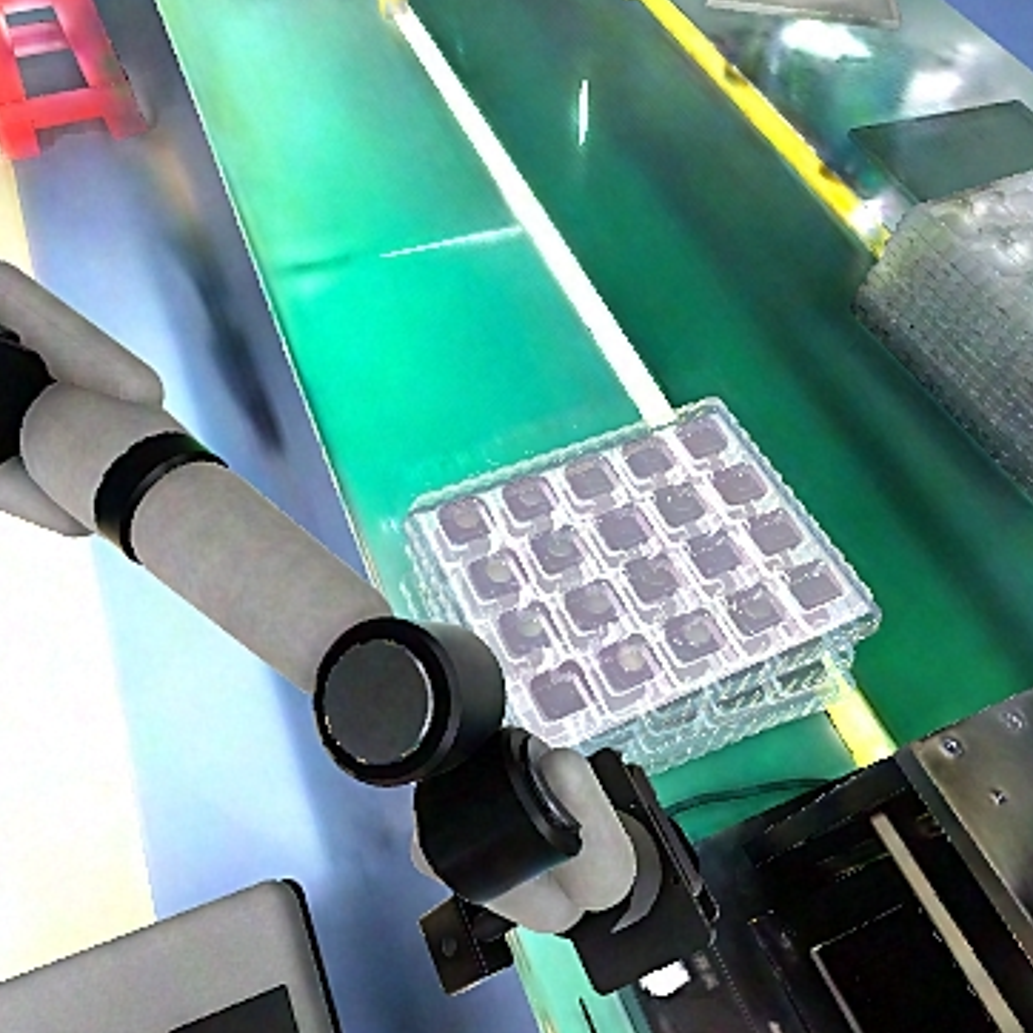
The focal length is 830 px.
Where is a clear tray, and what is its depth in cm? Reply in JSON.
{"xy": [612, 586], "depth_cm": 66.8}
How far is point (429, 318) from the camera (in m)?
0.942
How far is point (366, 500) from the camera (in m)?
0.808
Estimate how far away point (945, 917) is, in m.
0.405
